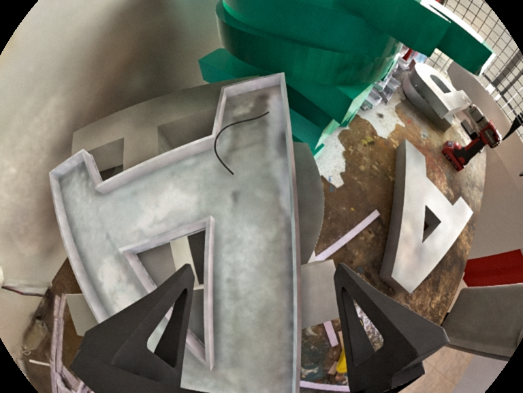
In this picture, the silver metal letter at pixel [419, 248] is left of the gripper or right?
right

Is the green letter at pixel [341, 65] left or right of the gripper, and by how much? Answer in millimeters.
right by 93

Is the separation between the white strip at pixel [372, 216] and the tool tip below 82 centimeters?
yes

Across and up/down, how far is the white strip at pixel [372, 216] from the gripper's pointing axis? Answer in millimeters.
right by 257 and down by 151

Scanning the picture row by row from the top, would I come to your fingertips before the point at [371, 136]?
no

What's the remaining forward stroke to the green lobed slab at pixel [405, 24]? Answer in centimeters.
8.6

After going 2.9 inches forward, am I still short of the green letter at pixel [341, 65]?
yes

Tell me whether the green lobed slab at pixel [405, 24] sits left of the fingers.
no

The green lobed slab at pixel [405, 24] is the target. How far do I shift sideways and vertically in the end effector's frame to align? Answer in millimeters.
right by 128 and up by 182

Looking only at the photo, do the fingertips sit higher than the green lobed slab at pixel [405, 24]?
no

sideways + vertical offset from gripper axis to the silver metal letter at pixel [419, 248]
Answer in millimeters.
right by 352 and down by 176

